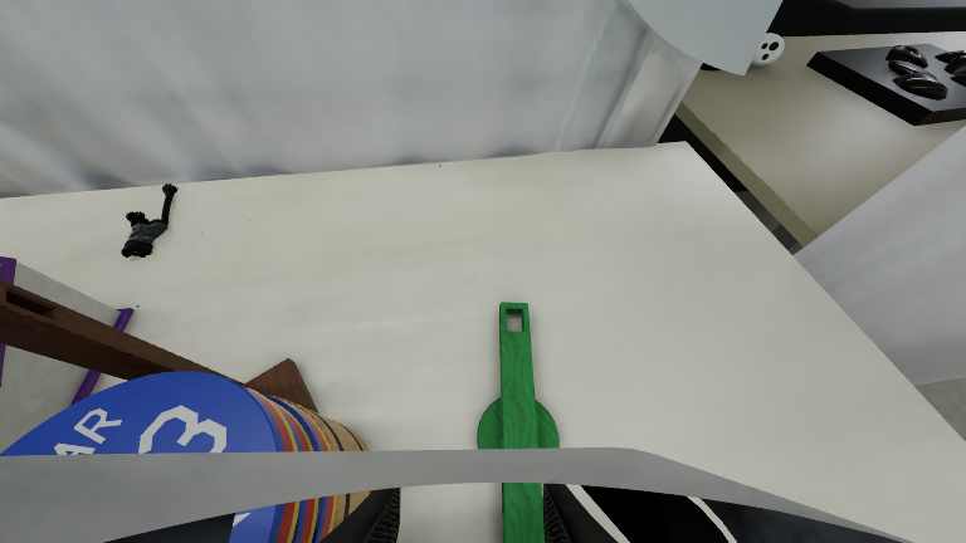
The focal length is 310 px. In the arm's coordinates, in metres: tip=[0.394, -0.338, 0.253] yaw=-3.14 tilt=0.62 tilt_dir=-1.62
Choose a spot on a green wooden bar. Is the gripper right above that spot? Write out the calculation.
Green wooden bar: pixel (530, 417)
Spot straight below the gripper: (470, 489)
Offset right in the image ≈ 0.050 m
Offset up in the image ≈ 0.051 m
Image right, in the arm's axes = (cos(yaw), sin(yaw)) = (cos(-3.14), sin(-3.14)) = (-1.000, -0.002)
Image up, in the arm's axes = (-sin(yaw), cos(yaw)) = (0.002, -1.000)
Move = offset right × image right + offset up × image up = 0.050 × (-1.000, -0.002) + 0.051 × (0.002, -1.000) = (-0.050, -0.051) m
Target = tip + move = (0.394, -0.338) + (-0.050, -0.051) = (0.344, -0.389) m
Length of the move = √((-0.050)² + (-0.051)²) = 0.071 m
Lined up (within 0.02 m)? 0.071 ≥ 0.02, so no
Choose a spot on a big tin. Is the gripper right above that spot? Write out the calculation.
Big tin: pixel (303, 417)
Spot straight below the gripper: (470, 489)
Offset right in the image ≈ -0.098 m
Offset up in the image ≈ 0.036 m
Image right, in the arm's axes = (cos(yaw), sin(yaw)) = (cos(-3.14), sin(-3.14)) = (-1.000, -0.002)
Image up, in the arm's axes = (-sin(yaw), cos(yaw)) = (0.002, -1.000)
Move = offset right × image right + offset up × image up = -0.098 × (-1.000, -0.002) + 0.036 × (0.002, -1.000) = (0.098, -0.036) m
Target = tip + move = (0.394, -0.338) + (0.098, -0.036) = (0.492, -0.374) m
Length of the move = √(0.098² + (-0.036)²) = 0.104 m
Lined up (within 0.02 m)? 0.104 ≥ 0.02, so no
